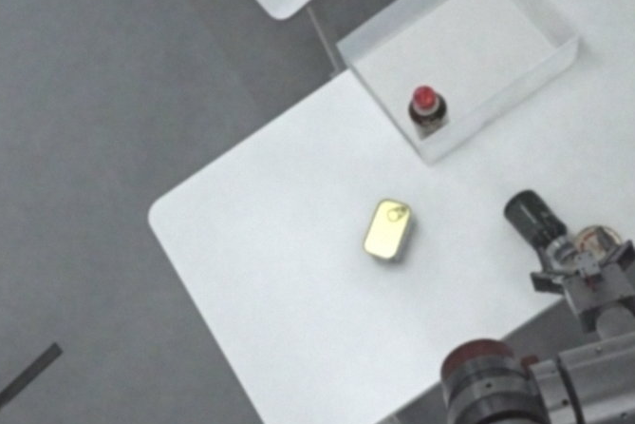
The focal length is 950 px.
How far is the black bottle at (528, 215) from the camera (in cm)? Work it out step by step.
True size ≈ 11.7 cm
Edges: (511, 196), (559, 248)
Size in the image = √((559 - 511)² + (248 - 196)²) = 71 px
Distance from the camera = focal length × true size / size in the image = 950 × 11.7 / 71 = 156.5 cm
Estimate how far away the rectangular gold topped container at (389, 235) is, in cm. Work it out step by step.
True size ≈ 10.5 cm
Edges: (377, 260), (399, 201)
Size in the image = √((399 - 377)² + (260 - 201)²) = 63 px
Distance from the camera = focal length × true size / size in the image = 950 × 10.5 / 63 = 158.3 cm
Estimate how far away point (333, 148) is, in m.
1.719
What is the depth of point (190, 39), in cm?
285.4
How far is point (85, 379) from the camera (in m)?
2.553
